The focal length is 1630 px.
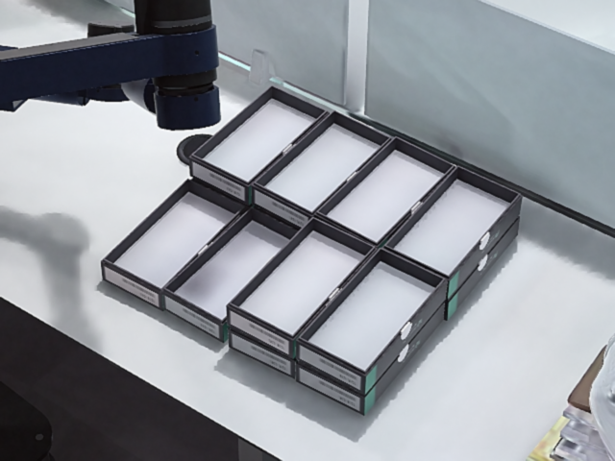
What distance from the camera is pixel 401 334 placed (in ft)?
6.812

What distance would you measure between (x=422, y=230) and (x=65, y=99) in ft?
1.699

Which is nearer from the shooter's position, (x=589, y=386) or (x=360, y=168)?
(x=589, y=386)

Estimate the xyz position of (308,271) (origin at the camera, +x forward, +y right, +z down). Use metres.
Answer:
(2.188, 0.002, 0.055)

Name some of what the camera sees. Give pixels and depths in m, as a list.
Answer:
- open box (137, 256): 2.271 m

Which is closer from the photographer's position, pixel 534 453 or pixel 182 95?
pixel 182 95

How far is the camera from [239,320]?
2113 mm

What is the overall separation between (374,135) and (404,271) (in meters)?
0.268

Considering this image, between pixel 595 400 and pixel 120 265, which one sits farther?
pixel 120 265

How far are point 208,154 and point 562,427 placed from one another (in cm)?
65.8

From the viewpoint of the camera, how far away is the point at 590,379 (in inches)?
80.10

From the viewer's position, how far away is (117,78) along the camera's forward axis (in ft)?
5.927

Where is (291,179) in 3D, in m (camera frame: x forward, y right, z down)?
(2.319, -0.022, -0.073)

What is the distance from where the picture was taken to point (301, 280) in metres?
2.175

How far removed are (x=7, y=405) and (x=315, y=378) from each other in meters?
0.692

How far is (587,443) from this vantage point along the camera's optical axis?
1.995 metres

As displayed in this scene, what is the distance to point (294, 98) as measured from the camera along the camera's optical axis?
2419 millimetres

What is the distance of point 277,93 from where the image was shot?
243.5 cm
